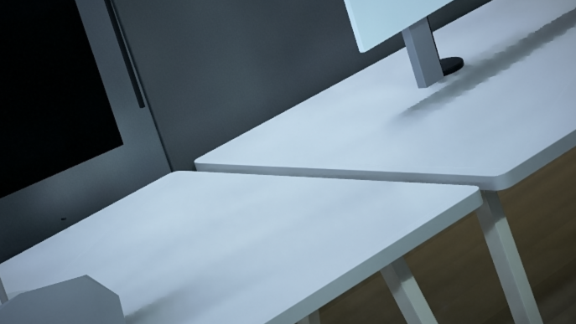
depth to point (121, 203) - 3.23 meters
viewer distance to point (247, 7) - 3.44 meters
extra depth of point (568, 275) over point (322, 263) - 1.60 meters
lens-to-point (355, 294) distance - 4.52 meters
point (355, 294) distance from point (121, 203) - 1.40 meters
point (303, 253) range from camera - 2.69 meters
